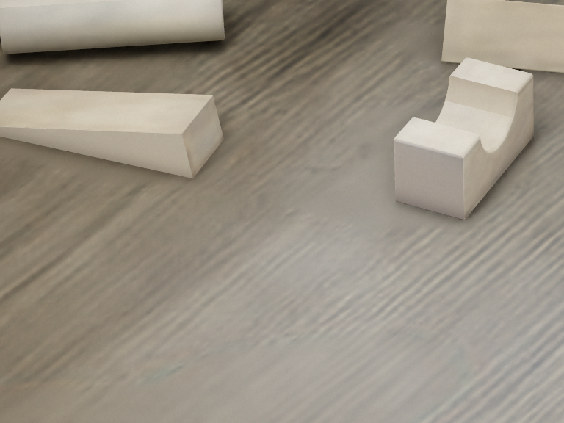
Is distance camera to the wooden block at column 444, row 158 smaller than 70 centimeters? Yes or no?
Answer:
no
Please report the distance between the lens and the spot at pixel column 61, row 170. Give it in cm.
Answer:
around 109.0 centimeters
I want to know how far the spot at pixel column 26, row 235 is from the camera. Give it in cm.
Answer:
around 105.7 centimeters
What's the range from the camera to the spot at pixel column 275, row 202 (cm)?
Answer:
around 106.7 centimeters
